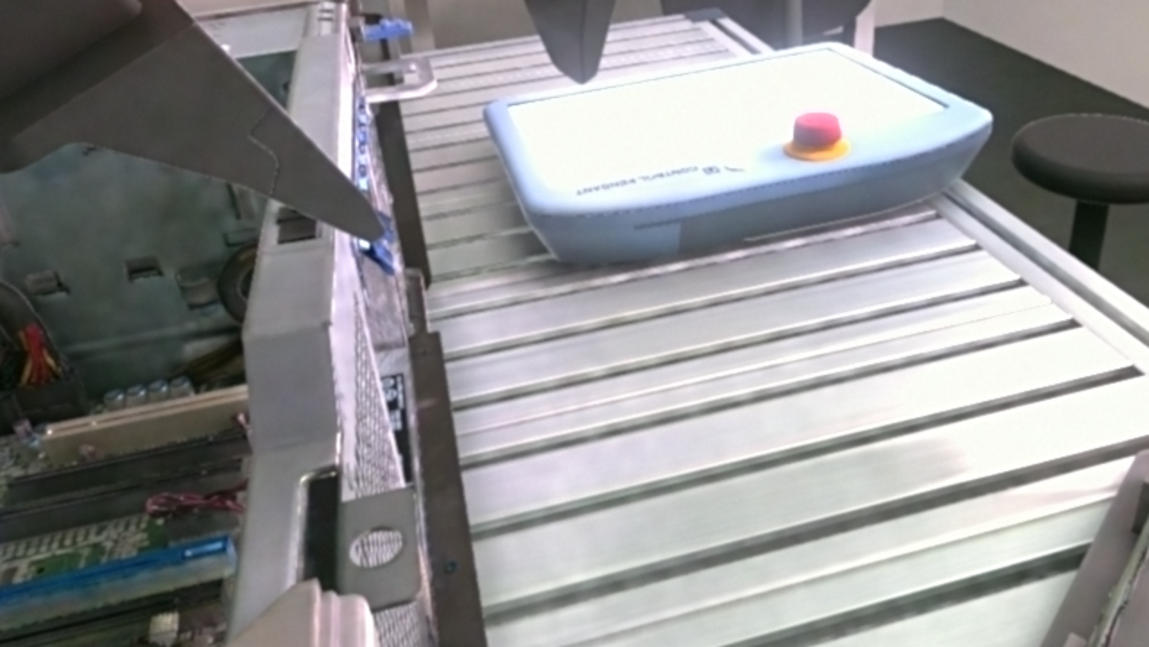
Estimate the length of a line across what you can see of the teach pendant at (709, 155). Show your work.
True size ≈ 29.3 cm
Edges: (513, 190), (980, 107)
Size in the image = √((980 − 513)² + (190 − 107)²) = 474 px
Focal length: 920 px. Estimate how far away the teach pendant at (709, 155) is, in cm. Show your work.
Depth = focal length × true size / size in the image = 920 × 29.3 / 474 = 56.9 cm
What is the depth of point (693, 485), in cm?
38.7
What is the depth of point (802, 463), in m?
0.379
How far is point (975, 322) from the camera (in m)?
0.455
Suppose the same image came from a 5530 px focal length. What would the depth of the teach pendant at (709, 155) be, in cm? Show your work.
Depth = focal length × true size / size in the image = 5530 × 29.3 / 474 = 341.8 cm
